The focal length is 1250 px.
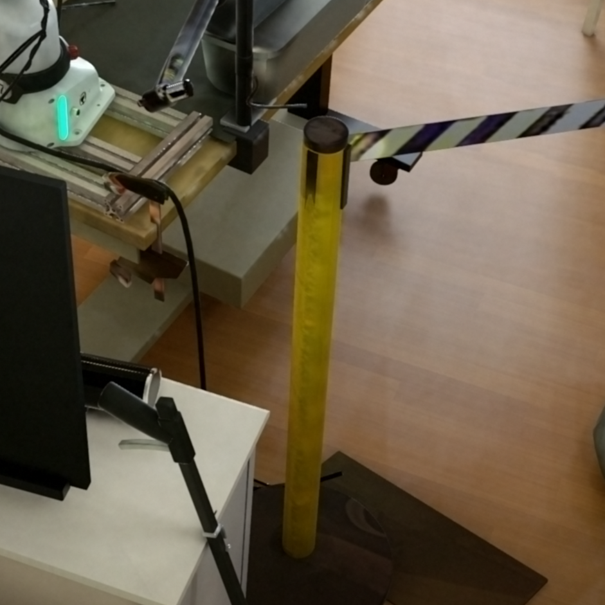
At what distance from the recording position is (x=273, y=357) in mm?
2774

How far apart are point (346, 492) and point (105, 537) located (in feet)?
3.010

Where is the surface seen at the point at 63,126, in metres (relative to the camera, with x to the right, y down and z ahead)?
(-0.381, -0.280, 1.992)

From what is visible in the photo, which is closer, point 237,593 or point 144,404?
point 144,404

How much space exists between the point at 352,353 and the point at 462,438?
0.322 m

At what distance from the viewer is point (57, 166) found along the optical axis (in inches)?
78.65

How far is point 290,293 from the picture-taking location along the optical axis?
2.916 metres

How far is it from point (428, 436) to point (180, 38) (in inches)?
47.44

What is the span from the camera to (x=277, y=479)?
2.544m

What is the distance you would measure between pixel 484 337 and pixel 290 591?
0.842 meters

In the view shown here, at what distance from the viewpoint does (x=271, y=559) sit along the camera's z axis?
232.3cm

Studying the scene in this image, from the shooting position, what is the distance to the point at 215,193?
2.797m

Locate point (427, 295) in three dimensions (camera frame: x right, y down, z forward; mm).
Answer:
(295, -17, 2938)

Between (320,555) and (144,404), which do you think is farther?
(320,555)

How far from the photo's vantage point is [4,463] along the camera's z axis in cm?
167.8

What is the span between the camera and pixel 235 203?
109.38 inches

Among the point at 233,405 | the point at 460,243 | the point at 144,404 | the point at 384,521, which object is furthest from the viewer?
the point at 460,243

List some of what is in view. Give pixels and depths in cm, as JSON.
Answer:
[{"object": "black pole", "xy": [162, 420], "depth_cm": 155.5}]
